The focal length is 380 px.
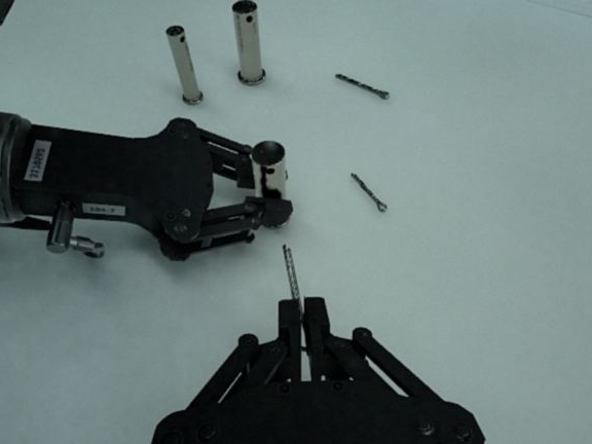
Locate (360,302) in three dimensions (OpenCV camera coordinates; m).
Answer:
(0.039, 0.050, 0.238)

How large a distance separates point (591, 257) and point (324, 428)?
239mm

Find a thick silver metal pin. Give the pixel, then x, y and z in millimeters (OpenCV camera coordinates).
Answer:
(251,28), at (-35, -152, 301)

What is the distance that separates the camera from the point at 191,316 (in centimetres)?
23.2

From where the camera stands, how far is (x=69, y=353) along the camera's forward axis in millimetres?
220

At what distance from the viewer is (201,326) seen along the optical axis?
0.751 feet

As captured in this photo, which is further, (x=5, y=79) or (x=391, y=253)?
(x=5, y=79)

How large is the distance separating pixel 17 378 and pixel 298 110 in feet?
0.882

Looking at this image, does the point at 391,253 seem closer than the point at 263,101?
Yes

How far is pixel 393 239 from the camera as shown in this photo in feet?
0.859

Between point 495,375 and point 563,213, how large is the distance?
132mm

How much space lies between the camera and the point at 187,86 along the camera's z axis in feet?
1.036

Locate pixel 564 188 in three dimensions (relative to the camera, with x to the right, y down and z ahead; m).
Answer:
(0.194, -0.024, 0.286)

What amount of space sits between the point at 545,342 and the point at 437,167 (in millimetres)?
136

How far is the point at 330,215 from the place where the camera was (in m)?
0.272

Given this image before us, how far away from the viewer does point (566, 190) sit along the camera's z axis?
0.285 meters

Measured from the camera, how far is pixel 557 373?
0.218 meters

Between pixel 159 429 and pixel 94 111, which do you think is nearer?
pixel 159 429

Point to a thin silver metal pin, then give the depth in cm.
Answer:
(174, 34), 27.9 cm
